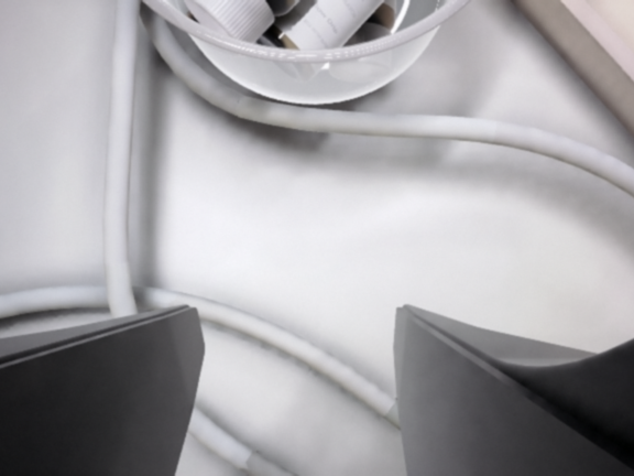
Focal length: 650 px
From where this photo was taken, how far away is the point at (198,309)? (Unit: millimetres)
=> It's about 214 millimetres away.
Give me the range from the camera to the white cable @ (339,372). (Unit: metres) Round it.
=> Somewhere near 0.21 metres.
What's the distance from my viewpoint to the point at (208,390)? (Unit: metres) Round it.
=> The camera is 0.22 metres from the point at (208,390).
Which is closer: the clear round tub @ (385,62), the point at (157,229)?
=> Looks like the clear round tub @ (385,62).
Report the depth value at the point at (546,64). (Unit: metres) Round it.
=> Maybe 0.23 metres.
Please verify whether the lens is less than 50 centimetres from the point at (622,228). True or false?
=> True
